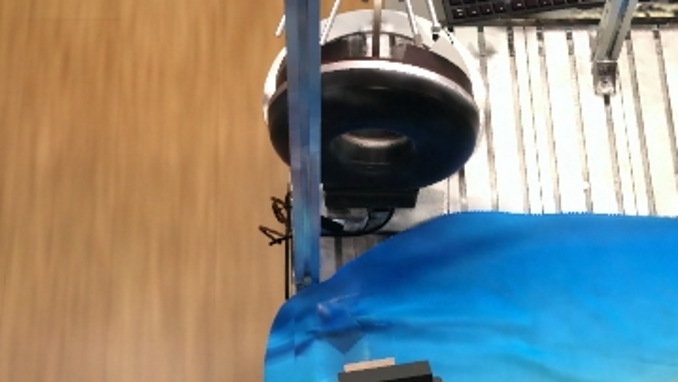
Question: I'd like the distance from the camera to the spot at (454, 6). In meters, please. Just the number.
Answer: 1.81

Question: Distance of the spot at (627, 125) from the lens? In meters, please. Just the number.
Answer: 1.73

Question: Where along the depth axis is the spot at (305, 354), counting from the camera? In meters, please. Just the number.
Answer: 1.58

Question: Estimate depth: the spot at (527, 104). In meters, please. Just the number.
Answer: 1.74

Question: Give me the depth of the spot at (626, 110). In meters, please. Just the number.
Answer: 1.74

Question: Depth of the spot at (658, 121) from the viewer? In meters, please. Just the number.
Answer: 1.73

